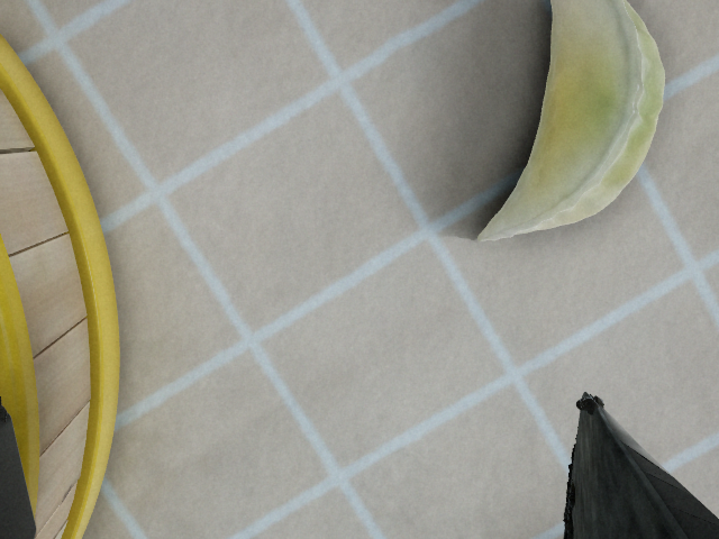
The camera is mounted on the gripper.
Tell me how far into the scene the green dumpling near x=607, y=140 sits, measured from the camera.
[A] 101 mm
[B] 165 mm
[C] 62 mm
B
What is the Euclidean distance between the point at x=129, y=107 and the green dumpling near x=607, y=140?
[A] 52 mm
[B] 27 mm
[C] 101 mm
C
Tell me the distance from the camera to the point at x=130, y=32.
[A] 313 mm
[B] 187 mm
B
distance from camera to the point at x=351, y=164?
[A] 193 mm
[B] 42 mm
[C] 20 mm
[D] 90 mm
A
